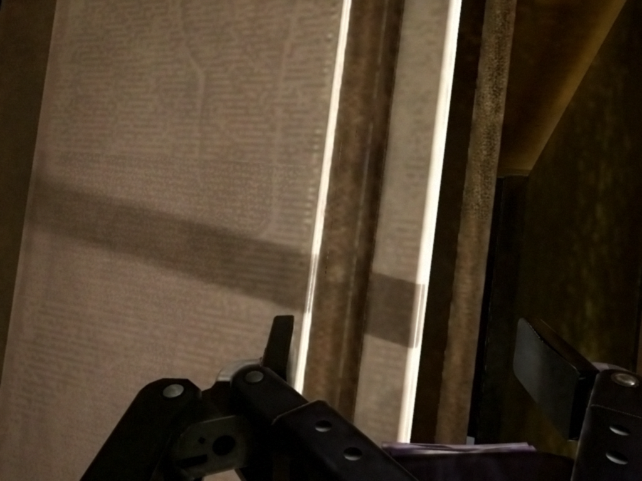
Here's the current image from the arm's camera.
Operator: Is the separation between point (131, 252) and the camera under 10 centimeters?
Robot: no
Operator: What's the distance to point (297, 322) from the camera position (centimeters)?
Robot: roughly 17.7 centimeters
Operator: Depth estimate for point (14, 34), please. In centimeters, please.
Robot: roughly 43.5 centimeters
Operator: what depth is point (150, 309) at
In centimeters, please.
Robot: roughly 20.0 centimeters
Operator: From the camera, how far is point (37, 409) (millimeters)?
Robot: roughly 218 millimeters
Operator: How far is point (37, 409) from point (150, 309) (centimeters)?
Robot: roughly 8.3 centimeters
